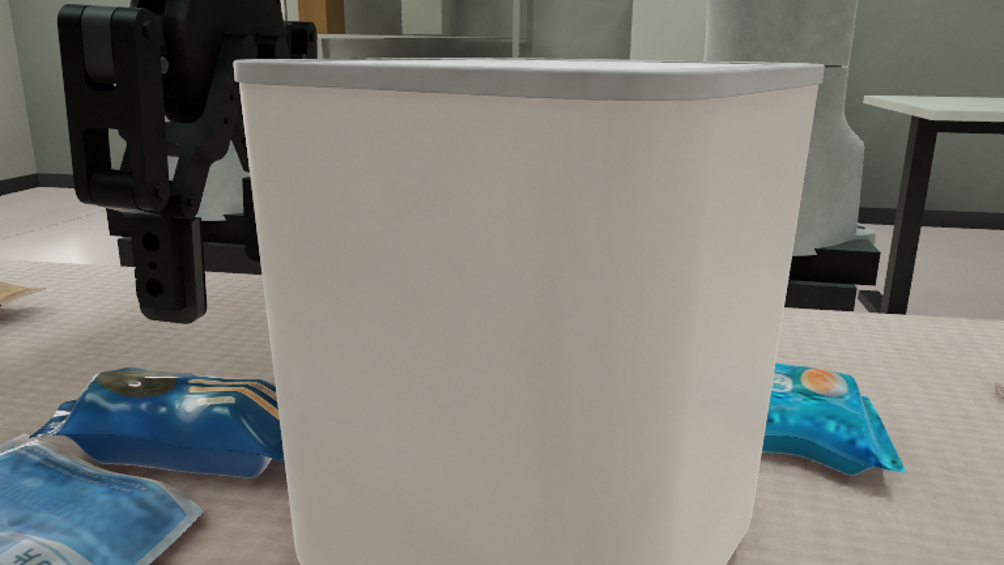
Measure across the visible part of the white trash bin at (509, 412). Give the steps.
Actual size ≈ 15.3 cm
Edges: (266, 311), (783, 311)
Size in pixels = 783 - 266 = 517 px
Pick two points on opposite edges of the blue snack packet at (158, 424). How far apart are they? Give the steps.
Actual size ≈ 4.4 cm
Edges: (155, 468), (163, 371)
Size in pixels = sqrt((163 - 155)^2 + (468 - 371)^2) = 97 px
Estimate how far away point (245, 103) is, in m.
0.208
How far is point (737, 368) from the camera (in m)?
0.216
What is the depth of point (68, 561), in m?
0.253
